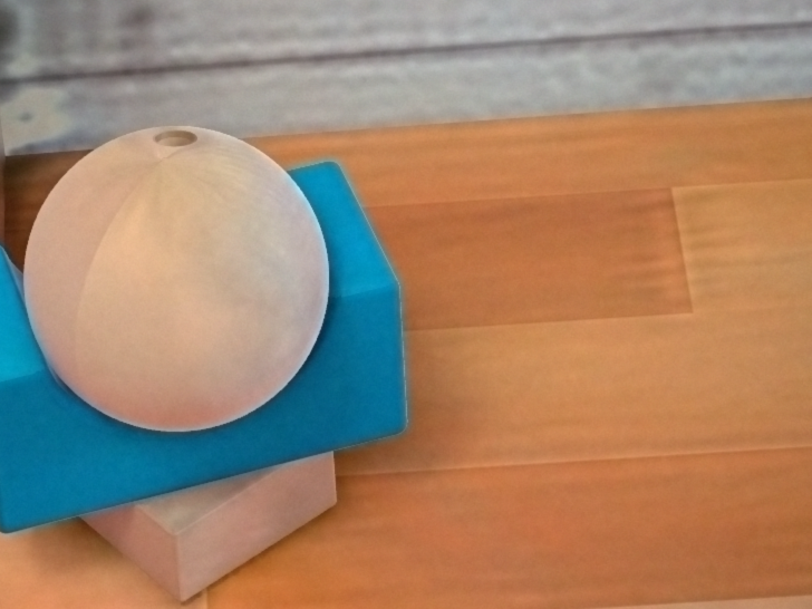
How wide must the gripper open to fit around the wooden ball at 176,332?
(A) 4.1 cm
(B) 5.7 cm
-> A
